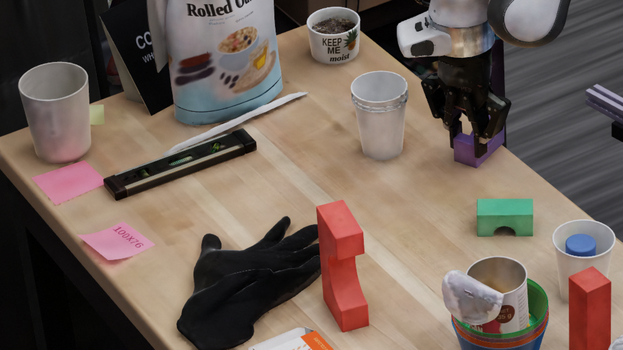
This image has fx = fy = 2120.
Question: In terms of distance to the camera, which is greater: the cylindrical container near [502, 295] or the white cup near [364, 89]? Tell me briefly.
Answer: The white cup is further away.

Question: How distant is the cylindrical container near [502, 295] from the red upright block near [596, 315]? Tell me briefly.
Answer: ~11 cm

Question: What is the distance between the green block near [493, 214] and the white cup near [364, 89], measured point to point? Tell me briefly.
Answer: I'd say 30 cm.

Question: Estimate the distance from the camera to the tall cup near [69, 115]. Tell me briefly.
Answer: Its depth is about 297 cm.

